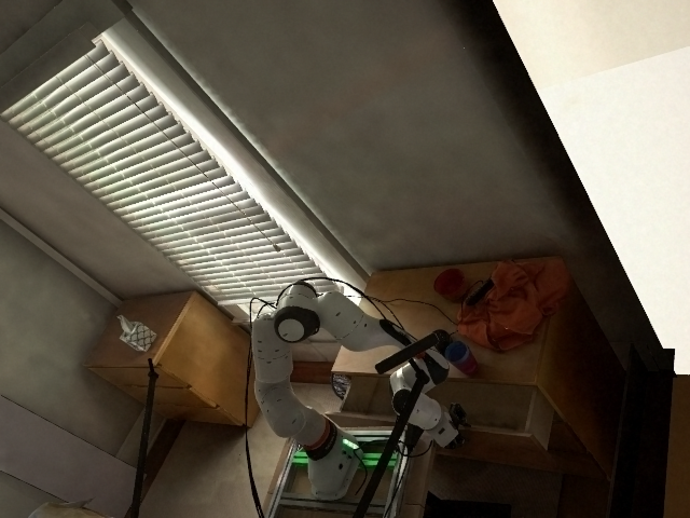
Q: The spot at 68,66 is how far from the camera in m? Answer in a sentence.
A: The depth is 1.96 metres.
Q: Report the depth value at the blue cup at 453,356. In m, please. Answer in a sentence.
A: It's roughly 1.88 metres from the lens.
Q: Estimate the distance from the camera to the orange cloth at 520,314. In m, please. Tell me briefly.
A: Roughly 1.84 metres.
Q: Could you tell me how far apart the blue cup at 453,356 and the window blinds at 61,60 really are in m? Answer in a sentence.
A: I'd say 1.61 metres.
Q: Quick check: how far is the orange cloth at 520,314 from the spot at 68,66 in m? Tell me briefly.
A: Around 1.68 metres.
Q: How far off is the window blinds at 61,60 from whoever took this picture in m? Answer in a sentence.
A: It's 1.95 metres away.
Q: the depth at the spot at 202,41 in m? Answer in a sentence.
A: It's about 1.81 metres away.
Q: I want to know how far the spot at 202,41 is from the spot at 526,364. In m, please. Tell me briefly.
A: Approximately 1.40 metres.
